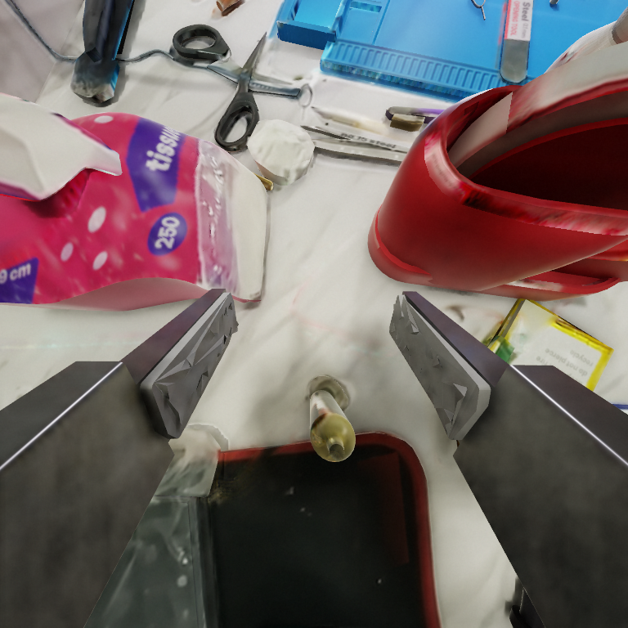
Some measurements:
Query: distance from camera to the black scissors at (237, 74)?
Result: 19.4 centimetres
Query: Is the crumpled white tissue at (284, 156) less than 10 centimetres out from the lens? (yes/no)
Result: No
Query: Check which of pixel (181, 594) and the silver metal pry card at (518, 18) is farther from the camera.
Result: The silver metal pry card at (518, 18)
Query: How far is the cylinder at (324, 390) from the silver metal pry card at (518, 18)?
Result: 34.0 centimetres
Query: What's the range from the camera to the silver tweezers at (330, 145)?
Result: 17.6 centimetres
Query: Pick the nearer of pixel (154, 588) and pixel (142, 193).
Result: Pixel (142, 193)
Query: nearer the camera? pixel (193, 197) or the cylinder at (324, 390)
Result: Pixel (193, 197)
Query: distance from camera to pixel (469, 23)?
Result: 17.9 centimetres
